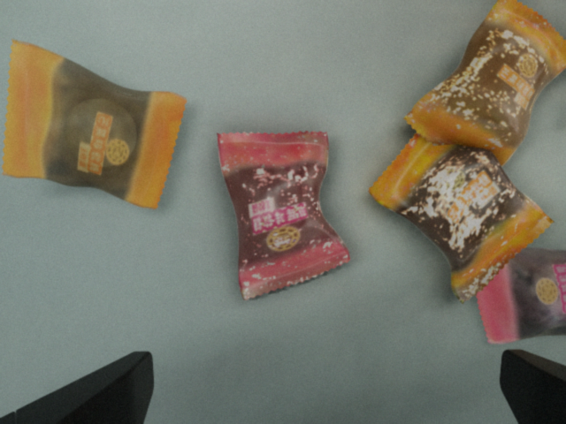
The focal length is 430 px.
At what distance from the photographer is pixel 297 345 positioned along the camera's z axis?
21.7cm

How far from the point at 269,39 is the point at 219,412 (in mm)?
184

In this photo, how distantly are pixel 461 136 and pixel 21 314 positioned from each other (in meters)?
0.22

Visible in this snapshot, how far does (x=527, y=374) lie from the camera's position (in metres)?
0.09

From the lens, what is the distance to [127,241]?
207 millimetres

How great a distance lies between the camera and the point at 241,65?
20.0 cm

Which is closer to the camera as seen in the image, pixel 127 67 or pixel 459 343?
pixel 127 67

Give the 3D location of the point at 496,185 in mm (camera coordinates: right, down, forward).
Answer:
(94, -12, 190)

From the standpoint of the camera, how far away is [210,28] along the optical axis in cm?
19.7

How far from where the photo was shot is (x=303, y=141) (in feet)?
0.64

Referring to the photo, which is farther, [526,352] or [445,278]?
[445,278]

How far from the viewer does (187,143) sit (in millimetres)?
203

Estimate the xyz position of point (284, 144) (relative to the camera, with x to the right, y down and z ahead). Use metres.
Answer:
(0.001, -0.030, 0.195)

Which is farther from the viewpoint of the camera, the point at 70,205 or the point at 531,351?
the point at 531,351

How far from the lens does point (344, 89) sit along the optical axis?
8.02 inches

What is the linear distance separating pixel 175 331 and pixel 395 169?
0.434 ft

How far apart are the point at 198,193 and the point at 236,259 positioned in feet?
0.12
